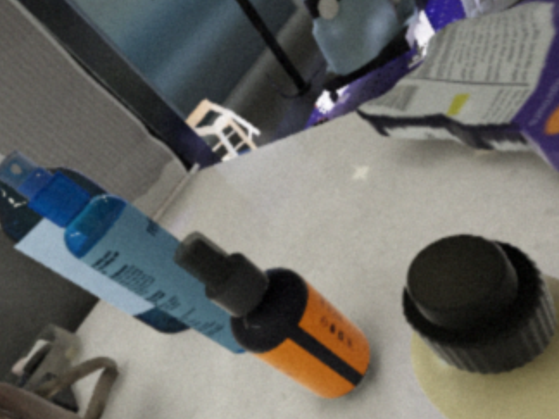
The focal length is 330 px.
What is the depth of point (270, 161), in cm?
48.9
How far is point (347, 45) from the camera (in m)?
0.58
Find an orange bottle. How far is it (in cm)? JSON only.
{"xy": [314, 356], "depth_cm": 16.3}
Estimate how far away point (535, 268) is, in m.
0.06
